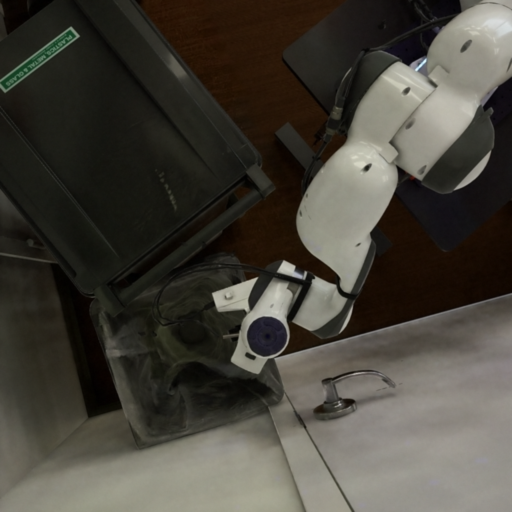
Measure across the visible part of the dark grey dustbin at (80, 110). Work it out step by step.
Actual span ~ 58.4 cm
Edge pixels: (16, 29), (195, 254)
Apparent span = sqrt((195 - 16)**2 + (254 - 29)**2) = 288 px
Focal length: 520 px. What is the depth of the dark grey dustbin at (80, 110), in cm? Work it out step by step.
Depth = focal length * actual span / apparent span = 520 * 58.4 / 288 = 105.4 cm
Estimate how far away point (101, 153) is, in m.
1.030
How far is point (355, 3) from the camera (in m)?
1.215
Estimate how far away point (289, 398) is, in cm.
126.0
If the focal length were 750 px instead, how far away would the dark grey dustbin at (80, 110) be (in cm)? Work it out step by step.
Depth = focal length * actual span / apparent span = 750 * 58.4 / 288 = 152.1 cm
